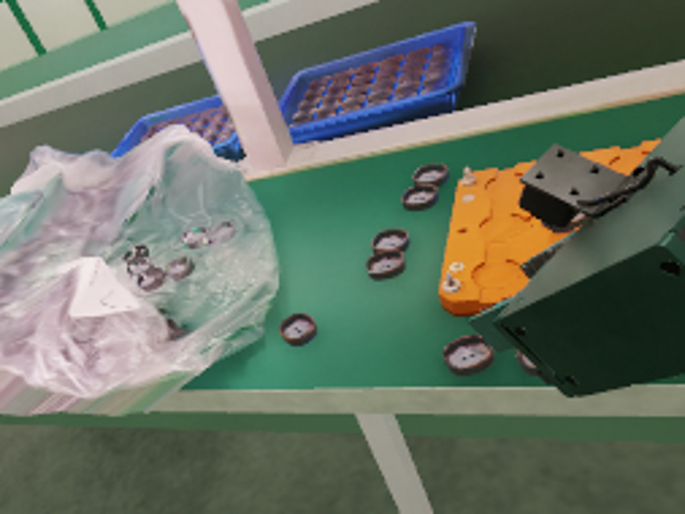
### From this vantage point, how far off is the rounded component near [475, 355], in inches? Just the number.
16

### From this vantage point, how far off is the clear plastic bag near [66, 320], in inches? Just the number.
20

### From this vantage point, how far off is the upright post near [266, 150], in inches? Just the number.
27

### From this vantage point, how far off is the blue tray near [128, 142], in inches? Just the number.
37

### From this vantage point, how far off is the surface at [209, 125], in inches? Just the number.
36

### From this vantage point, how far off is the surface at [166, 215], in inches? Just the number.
26

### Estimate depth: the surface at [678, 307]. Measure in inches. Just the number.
8

